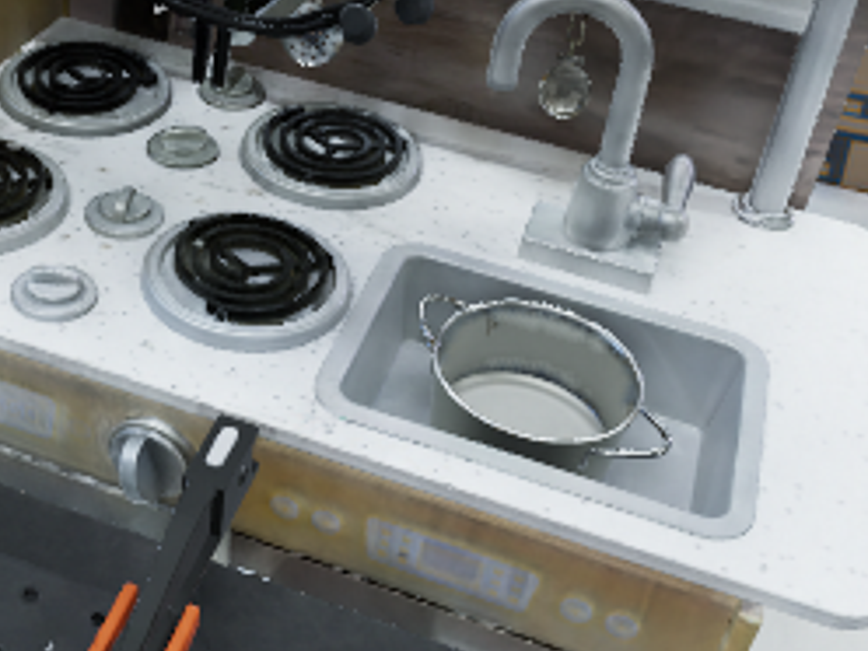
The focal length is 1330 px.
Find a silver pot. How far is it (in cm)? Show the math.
Location: (537, 414)
Edge pixels: (427, 346), (660, 421)
Apparent size = √((660 - 427)² + (421 - 346)²) = 245 px
True size ≈ 14.6 cm
Distance = focal length × true size / apparent size = 1330 × 14.6 / 245 = 79.3 cm
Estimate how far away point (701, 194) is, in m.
0.996
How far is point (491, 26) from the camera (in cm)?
100.4
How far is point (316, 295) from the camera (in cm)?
82.5
